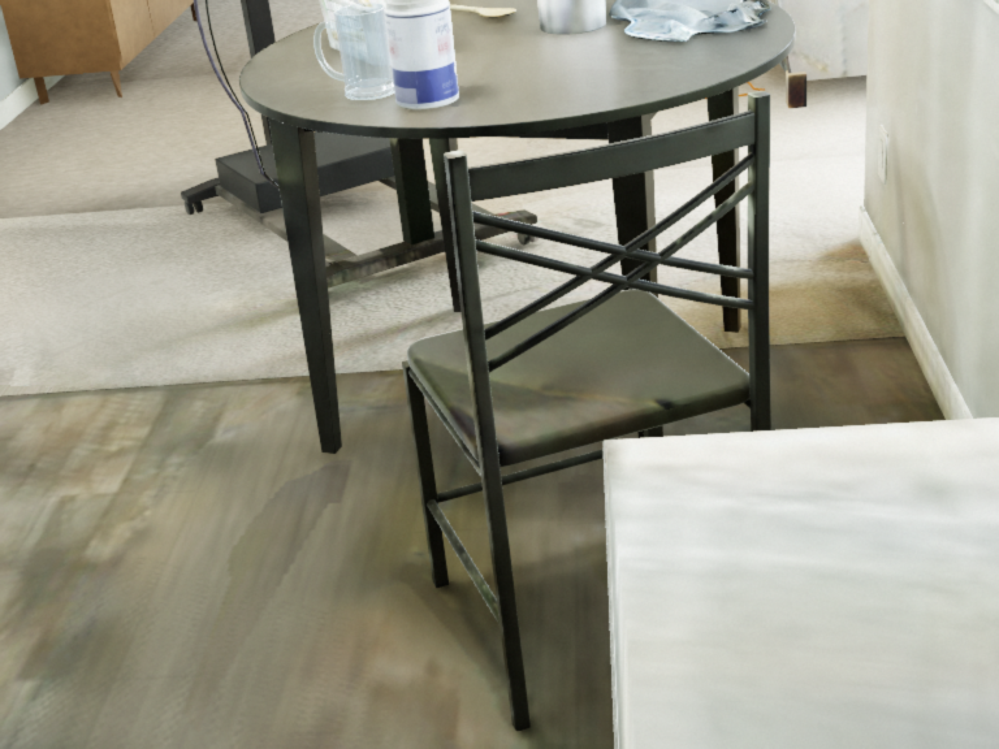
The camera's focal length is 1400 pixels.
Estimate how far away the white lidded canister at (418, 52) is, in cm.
237.8
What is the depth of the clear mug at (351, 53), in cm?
244.6
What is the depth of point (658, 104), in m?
2.27
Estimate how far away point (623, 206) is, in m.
2.38
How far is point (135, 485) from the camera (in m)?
2.83
